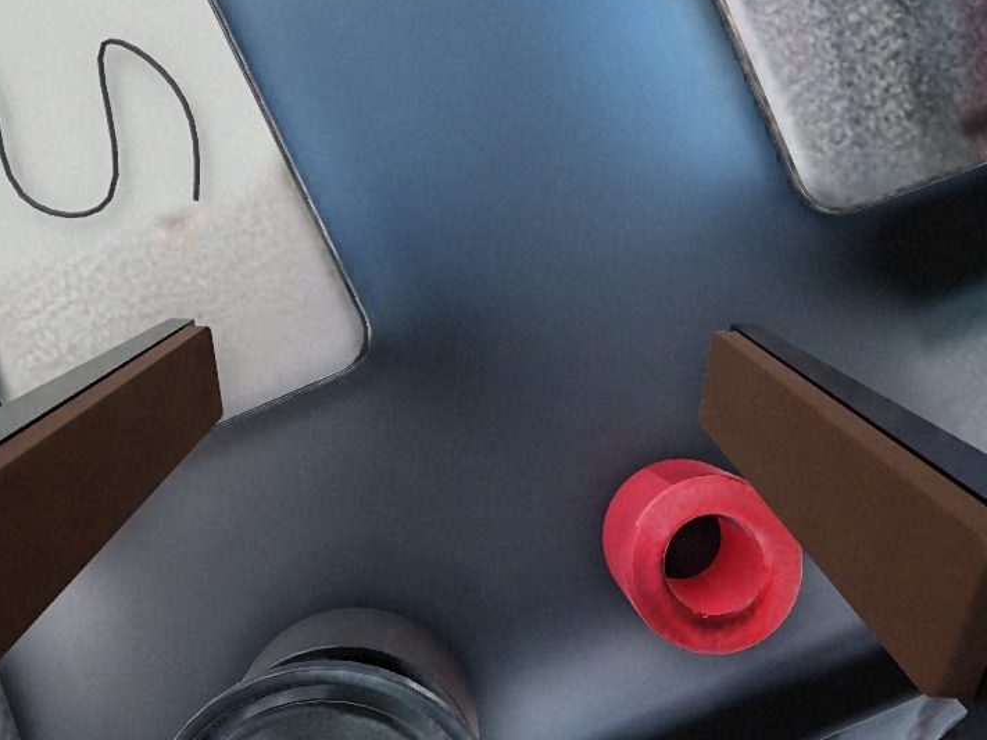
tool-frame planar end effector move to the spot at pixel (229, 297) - Left 4.5 cm, up 0.5 cm.
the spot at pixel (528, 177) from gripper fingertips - 4.9 cm.
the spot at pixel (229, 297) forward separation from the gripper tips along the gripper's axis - 2.5 cm.
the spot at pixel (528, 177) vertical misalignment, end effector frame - Up 2.7 cm.
